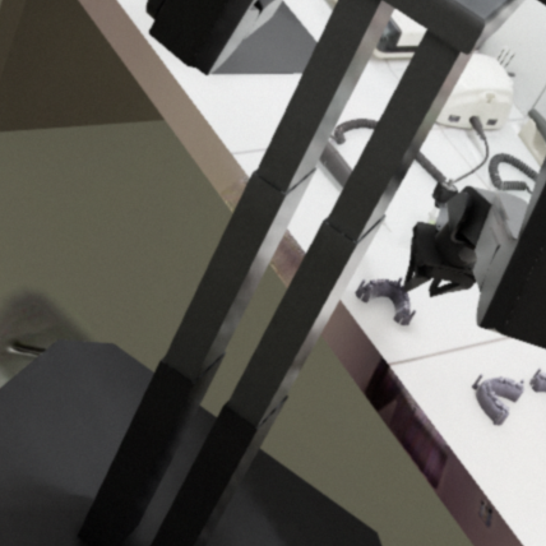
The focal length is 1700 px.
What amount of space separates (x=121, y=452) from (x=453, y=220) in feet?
1.677

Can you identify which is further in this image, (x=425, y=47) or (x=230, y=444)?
(x=230, y=444)

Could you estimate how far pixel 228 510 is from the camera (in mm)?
2382

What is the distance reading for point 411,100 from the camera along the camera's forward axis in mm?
1715

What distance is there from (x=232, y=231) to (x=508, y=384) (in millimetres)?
556

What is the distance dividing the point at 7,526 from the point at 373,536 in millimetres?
547

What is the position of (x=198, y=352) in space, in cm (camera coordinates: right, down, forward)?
(-8.8, 9.4, 200.2)

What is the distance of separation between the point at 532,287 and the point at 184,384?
18.06 inches

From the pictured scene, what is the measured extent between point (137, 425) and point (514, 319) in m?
0.527

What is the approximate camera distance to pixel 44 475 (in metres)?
2.304

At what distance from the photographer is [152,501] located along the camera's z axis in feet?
7.682

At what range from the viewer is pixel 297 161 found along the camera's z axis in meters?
1.815

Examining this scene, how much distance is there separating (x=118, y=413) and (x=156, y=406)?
378mm

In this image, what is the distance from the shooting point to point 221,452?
2054mm

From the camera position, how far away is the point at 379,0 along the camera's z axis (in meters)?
1.682

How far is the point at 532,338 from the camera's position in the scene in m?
1.836

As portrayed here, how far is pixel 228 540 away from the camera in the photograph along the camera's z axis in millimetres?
2343

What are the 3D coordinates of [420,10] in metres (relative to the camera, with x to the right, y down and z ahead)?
(0.143, -0.254, 1.654)

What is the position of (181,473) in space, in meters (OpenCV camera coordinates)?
(-0.129, 0.284, 2.400)
